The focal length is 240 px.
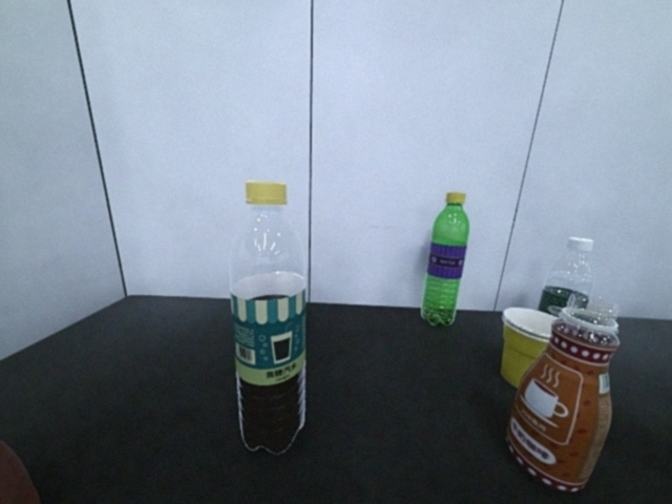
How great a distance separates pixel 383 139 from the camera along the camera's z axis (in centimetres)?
44.1

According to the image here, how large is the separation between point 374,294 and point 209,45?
550 millimetres

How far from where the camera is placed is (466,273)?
50.1cm

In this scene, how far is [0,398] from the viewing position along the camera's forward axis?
26.5cm

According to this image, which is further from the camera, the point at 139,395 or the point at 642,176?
the point at 642,176

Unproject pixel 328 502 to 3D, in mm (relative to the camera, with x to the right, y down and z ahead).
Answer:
(-6, 197, 188)

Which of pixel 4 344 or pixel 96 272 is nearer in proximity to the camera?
pixel 4 344

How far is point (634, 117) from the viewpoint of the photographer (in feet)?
1.39

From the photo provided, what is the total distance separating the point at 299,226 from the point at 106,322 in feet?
1.24

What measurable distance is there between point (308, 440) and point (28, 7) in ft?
2.29

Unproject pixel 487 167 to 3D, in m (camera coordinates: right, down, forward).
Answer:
(0.286, -0.159, 0.449)

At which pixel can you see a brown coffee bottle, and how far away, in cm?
[565, 395], 18.4 cm

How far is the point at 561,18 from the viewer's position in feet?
1.28

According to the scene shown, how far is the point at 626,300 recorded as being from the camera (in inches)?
20.02

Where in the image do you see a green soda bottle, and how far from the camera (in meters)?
[443, 293], 0.425 meters

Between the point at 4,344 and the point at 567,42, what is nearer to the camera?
the point at 4,344

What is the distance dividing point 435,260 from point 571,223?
30.3 centimetres

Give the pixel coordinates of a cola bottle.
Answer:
(280, 391)

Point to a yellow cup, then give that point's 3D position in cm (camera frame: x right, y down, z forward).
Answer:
(542, 326), at (28.2, 10.1, 32.6)

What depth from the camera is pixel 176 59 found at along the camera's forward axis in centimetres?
41.6

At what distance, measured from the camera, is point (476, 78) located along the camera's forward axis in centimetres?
41.4
